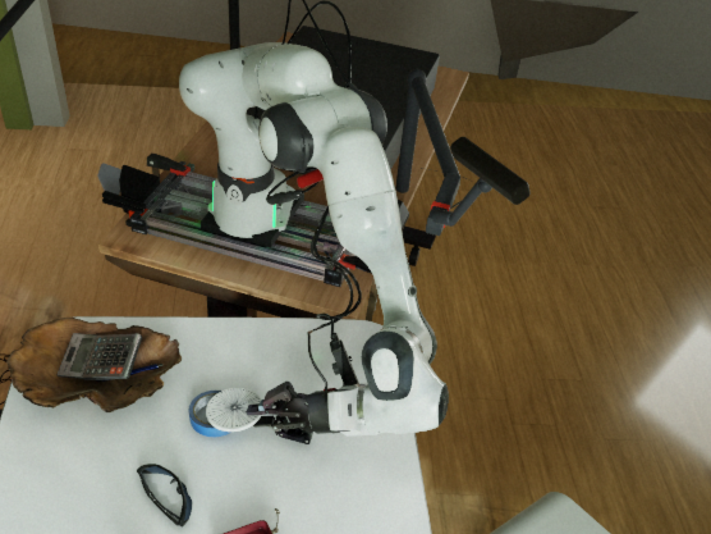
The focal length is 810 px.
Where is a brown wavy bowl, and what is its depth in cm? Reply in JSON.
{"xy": [32, 368], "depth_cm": 152.7}
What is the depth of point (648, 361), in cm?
274.1
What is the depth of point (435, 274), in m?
3.006
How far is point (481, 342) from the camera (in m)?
2.765
